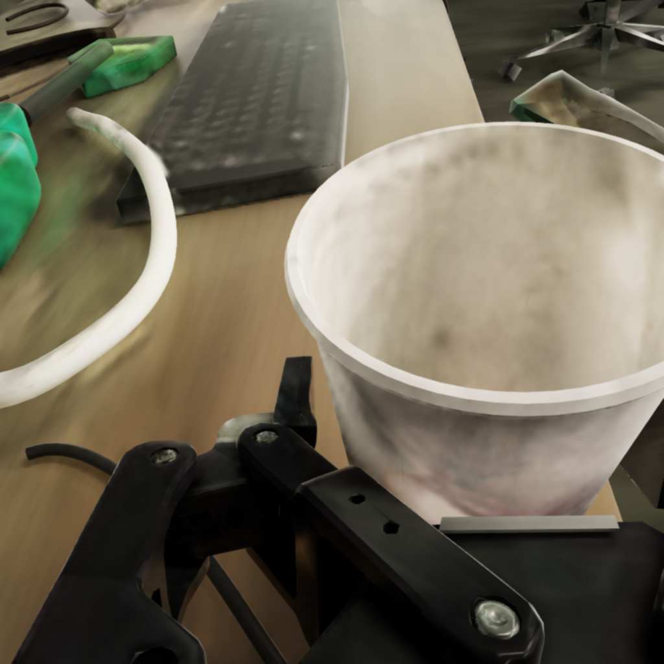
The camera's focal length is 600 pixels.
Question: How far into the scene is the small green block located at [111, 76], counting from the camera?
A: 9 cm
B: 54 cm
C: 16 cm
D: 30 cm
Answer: B

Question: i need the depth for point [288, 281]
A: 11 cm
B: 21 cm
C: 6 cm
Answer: A

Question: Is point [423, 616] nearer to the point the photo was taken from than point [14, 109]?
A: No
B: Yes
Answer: B

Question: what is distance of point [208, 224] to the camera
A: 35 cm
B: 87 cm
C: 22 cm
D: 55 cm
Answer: A

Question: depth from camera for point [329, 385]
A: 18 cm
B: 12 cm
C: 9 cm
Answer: B

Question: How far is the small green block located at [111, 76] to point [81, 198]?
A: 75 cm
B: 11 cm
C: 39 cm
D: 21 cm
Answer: D

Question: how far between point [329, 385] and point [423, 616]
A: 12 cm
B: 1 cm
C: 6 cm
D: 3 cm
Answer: C

